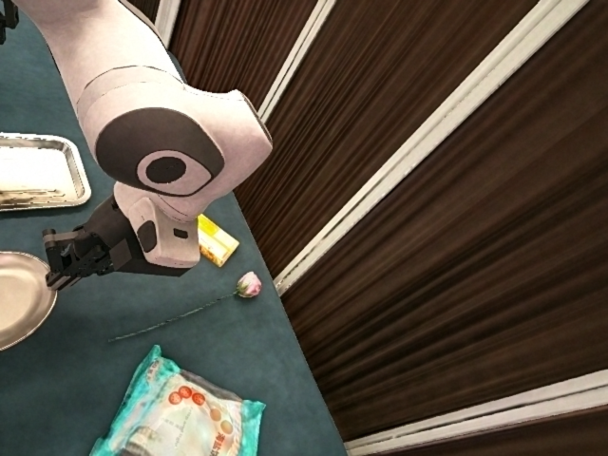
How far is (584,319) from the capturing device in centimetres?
45.7

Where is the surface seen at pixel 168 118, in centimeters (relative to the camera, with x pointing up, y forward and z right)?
(8.4, 24.2, -10.4)

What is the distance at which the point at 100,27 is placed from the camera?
0.259 meters

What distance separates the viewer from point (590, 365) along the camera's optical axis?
0.466 metres

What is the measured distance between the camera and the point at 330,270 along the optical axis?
0.726m

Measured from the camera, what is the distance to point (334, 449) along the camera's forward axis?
1.898ft

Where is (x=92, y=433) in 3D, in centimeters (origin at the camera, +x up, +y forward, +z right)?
(-27.6, 42.4, -28.4)

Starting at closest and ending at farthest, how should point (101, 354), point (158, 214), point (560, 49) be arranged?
point (158, 214) < point (560, 49) < point (101, 354)

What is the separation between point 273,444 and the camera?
0.531 metres

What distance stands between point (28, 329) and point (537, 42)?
0.731 metres

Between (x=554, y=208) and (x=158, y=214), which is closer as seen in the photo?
(x=158, y=214)

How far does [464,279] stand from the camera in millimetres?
547

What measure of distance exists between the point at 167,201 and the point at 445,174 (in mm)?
425

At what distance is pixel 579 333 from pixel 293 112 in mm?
751

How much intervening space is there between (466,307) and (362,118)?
41.7 cm

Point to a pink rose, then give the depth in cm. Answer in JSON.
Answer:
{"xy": [250, 283], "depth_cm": 64.5}

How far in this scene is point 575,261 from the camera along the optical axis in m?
0.445

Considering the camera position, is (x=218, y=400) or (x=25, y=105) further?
(x=25, y=105)
